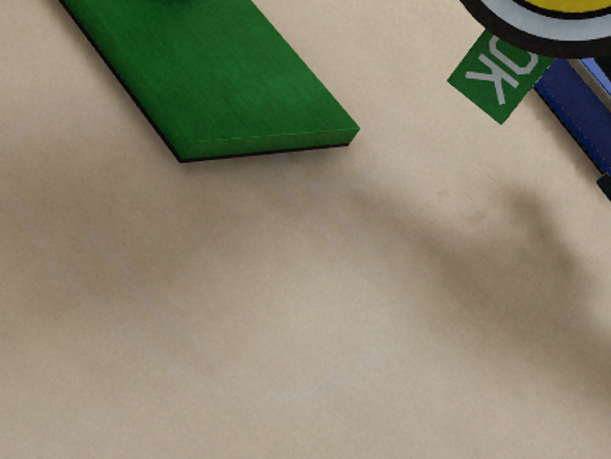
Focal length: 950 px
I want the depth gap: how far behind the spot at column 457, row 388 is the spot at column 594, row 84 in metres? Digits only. 0.195
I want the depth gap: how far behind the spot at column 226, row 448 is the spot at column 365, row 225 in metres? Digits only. 0.108
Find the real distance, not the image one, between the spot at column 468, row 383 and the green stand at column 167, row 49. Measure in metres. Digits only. 0.158
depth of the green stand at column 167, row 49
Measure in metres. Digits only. 0.343
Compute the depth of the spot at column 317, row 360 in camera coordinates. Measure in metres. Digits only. 0.283
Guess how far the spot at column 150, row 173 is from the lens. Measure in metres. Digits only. 0.305
